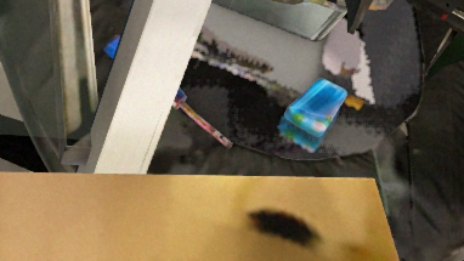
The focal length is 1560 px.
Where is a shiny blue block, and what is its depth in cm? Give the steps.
Position in the image: (313, 101)
Edges: (301, 95), (334, 116)
Size in pixels = √((334 − 301)² + (116 − 95)²) = 39 px
Actual size ≈ 2.9 cm
Distance from the camera = focal length × actual size / size in pixels = 1560 × 2.9 / 39 = 116.0 cm
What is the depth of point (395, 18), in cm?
126.6
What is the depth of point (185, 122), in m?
1.104
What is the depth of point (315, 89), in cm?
115.6
